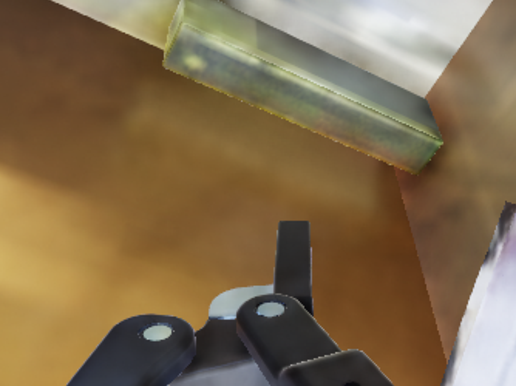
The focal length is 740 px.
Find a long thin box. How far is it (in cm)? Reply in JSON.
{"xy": [391, 122], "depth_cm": 32.0}
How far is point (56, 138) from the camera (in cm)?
25.6
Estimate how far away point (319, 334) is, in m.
0.116
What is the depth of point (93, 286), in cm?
21.5
